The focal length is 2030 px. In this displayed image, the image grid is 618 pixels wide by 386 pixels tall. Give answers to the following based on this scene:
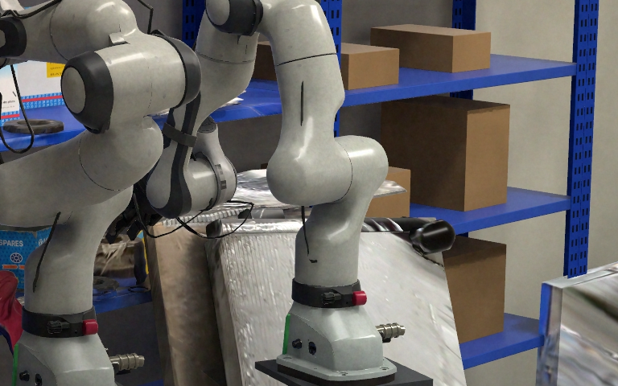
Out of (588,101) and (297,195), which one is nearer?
(297,195)

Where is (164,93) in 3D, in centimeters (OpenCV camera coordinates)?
(-21.4, -14.7, 300.8)

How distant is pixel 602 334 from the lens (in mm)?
5319

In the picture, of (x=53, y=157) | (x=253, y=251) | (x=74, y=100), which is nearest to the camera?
(x=74, y=100)

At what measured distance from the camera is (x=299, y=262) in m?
3.514

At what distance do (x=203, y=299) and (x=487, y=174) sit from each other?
3.810 feet

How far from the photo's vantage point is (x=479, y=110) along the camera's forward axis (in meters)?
5.021

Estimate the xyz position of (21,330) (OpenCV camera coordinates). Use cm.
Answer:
(-54.4, 25.9, 384.7)

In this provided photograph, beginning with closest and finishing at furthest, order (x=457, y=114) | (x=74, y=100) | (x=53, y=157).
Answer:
(x=74, y=100), (x=53, y=157), (x=457, y=114)

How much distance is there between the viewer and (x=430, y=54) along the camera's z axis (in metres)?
4.977

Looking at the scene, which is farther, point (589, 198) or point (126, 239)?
point (589, 198)

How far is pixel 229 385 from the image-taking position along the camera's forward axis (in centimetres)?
409.5

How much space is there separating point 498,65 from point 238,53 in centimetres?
160.3

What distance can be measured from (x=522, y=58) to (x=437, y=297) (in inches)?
42.55

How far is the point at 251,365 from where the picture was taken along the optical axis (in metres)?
4.071

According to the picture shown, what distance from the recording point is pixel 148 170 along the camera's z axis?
306.4 cm

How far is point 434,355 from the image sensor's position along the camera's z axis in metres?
4.369

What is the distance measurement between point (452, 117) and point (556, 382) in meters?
0.751

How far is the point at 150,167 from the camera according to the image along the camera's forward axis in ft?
10.045

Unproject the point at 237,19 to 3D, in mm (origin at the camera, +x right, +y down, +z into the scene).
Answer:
(-122, -298, 3499)

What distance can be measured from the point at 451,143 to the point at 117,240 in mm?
1124

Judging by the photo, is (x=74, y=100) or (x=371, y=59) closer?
(x=74, y=100)

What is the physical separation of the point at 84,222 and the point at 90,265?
2.91 inches
